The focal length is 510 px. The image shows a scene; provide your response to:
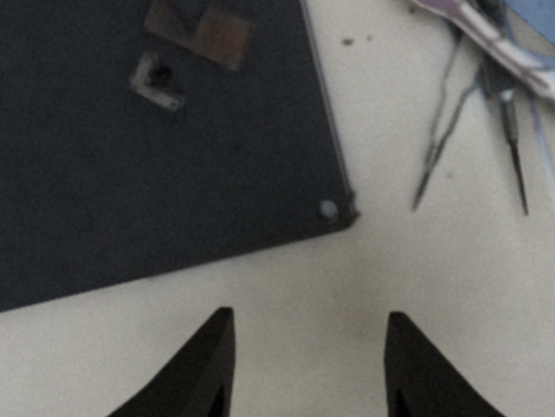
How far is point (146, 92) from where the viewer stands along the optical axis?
192 millimetres

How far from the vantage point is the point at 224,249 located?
0.20 metres

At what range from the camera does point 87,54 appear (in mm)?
193

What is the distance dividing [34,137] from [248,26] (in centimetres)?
9.1

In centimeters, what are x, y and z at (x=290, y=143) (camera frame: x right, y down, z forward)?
(0.5, -2.5, 19.7)

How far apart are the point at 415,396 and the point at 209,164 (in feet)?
0.44

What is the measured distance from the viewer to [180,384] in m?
0.08

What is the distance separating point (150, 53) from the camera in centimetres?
19.3

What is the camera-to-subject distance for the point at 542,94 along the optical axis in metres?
0.18

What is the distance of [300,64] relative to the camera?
0.19 m

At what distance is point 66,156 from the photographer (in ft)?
0.65

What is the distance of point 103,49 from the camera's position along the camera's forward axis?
0.633ft

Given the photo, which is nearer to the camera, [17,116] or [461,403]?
[461,403]

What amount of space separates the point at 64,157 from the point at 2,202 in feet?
0.10

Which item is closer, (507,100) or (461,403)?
(461,403)

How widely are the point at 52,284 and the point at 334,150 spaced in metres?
0.12

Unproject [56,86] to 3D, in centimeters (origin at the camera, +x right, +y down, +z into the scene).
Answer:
(-8.3, -4.6, 19.4)

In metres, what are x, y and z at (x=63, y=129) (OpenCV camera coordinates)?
(-0.081, -0.030, 0.196)

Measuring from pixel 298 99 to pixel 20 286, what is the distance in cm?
12.8

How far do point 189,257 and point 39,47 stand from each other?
9.7 centimetres
